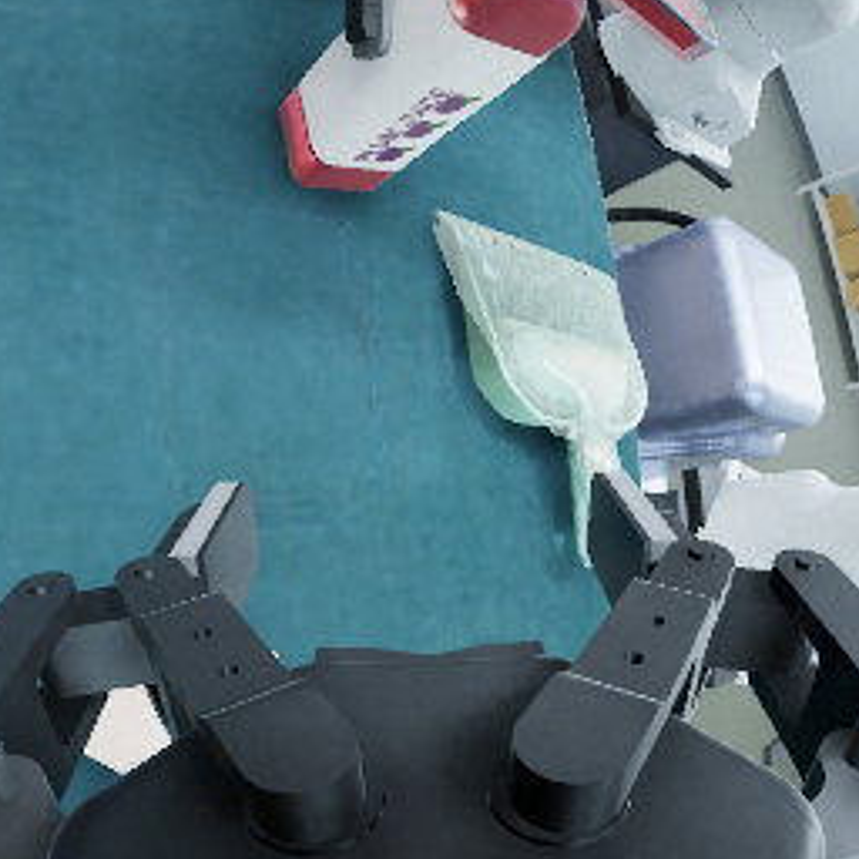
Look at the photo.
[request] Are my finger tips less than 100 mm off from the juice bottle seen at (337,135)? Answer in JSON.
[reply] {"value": false}
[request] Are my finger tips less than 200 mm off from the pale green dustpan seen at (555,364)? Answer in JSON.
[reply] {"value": false}
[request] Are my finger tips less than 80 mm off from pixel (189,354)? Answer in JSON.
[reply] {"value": false}
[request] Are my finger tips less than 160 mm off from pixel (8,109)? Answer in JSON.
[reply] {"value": false}
